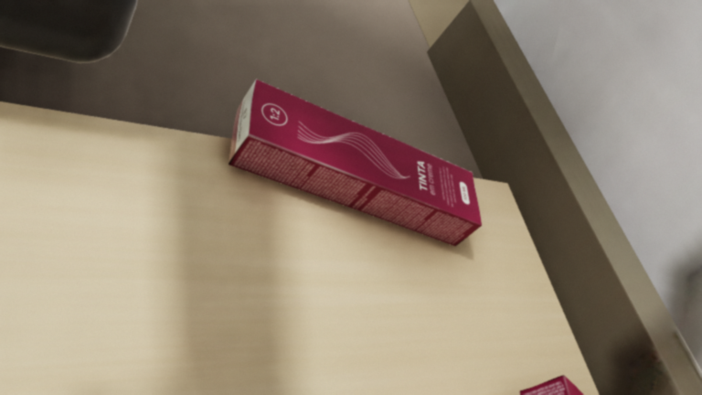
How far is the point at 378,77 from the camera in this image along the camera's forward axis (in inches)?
22.45

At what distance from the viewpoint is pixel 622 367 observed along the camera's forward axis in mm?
433

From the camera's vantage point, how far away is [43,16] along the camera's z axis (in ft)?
0.931

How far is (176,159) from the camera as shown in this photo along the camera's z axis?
1.110 feet

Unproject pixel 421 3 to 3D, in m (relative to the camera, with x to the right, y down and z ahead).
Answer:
(0.080, -0.219, 0.676)

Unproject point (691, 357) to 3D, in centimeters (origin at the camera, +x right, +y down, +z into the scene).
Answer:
(23.3, 10.9, 41.1)

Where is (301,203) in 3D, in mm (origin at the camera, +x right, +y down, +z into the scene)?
(-31, 4, 370)

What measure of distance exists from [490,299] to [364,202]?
11.5 centimetres

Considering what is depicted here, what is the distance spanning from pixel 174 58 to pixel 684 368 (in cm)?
41.7

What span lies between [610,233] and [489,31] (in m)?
0.230

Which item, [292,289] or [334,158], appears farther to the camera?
[334,158]

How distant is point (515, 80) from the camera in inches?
21.42

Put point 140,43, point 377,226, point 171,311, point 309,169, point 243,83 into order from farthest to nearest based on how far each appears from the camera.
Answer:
point 243,83, point 140,43, point 377,226, point 309,169, point 171,311

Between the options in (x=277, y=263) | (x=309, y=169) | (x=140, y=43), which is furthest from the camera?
(x=140, y=43)

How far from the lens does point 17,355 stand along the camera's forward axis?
0.797 ft

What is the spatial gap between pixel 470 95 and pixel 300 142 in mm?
284

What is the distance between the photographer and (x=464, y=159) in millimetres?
566

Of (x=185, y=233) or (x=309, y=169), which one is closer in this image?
(x=185, y=233)

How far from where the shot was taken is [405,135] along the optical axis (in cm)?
53.7

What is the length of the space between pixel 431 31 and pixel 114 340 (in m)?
0.500

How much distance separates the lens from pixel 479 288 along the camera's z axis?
41.5 cm

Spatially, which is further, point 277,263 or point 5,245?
point 277,263

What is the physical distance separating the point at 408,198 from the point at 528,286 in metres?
0.132
